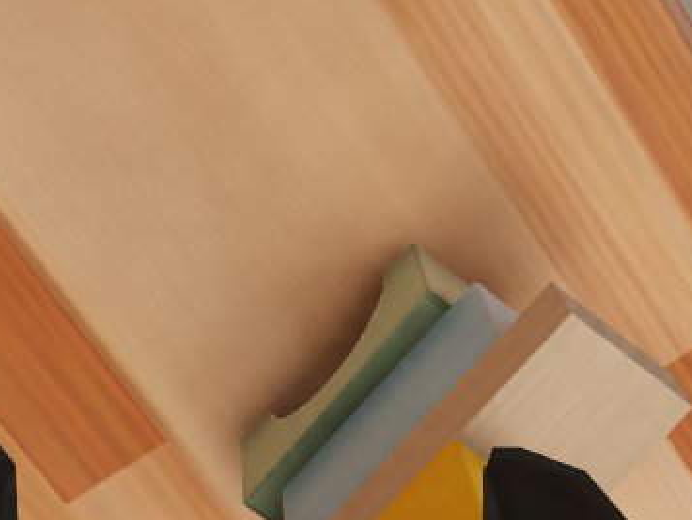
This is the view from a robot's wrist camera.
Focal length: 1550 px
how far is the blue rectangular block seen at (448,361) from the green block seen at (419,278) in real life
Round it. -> About 3 cm
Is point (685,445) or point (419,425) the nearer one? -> Point (419,425)
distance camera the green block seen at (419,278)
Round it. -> About 32 cm
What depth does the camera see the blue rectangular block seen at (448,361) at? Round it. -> About 29 cm
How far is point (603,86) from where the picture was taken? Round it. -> About 33 cm
